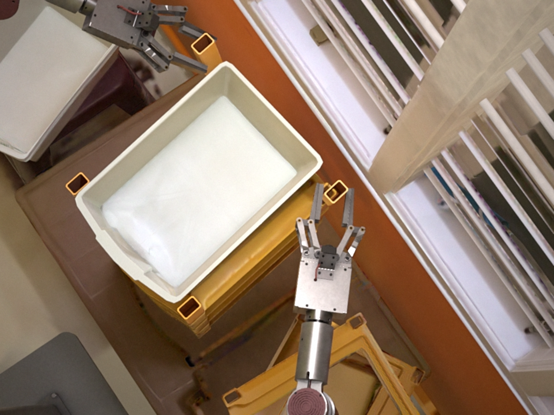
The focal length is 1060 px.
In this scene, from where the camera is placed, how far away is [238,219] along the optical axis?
1.82 m

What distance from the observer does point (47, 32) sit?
2.31m

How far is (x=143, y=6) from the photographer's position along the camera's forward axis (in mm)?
1685

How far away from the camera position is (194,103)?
5.765 feet

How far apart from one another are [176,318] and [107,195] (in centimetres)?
52.8

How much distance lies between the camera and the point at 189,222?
1.81 meters

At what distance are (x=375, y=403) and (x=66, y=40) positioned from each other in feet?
3.36

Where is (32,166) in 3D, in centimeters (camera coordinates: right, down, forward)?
(-55.0, -9.3, 239.2)

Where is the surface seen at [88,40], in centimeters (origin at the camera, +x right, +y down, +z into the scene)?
(-41.1, -36.4, 231.0)

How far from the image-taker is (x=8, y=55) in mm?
2298

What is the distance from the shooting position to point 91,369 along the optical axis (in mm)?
2629

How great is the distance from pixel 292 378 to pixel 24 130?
2.543ft

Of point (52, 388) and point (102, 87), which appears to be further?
point (52, 388)

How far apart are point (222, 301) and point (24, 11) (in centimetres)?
79.8

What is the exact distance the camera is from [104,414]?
8.570 feet

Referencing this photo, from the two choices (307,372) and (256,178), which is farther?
(256,178)

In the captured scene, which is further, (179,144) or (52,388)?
(52,388)
